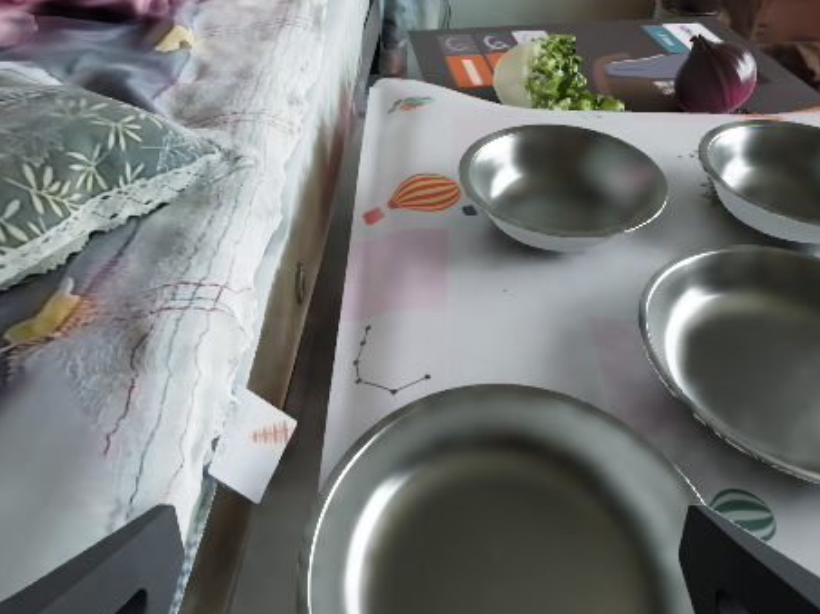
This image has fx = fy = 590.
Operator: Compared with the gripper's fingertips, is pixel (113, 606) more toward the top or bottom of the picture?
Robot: bottom
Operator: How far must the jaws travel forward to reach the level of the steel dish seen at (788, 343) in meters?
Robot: 0.257
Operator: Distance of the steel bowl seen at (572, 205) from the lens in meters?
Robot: 0.503
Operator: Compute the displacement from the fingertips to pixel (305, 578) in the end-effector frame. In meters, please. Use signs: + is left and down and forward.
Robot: 0.053, 0.120, 0.092
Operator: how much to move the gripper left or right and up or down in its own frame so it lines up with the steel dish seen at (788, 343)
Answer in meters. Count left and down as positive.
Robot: -0.237, 0.097
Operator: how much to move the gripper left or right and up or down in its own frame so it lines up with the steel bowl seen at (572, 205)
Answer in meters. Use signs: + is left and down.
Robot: -0.121, 0.042
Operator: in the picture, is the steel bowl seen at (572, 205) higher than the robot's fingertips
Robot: yes
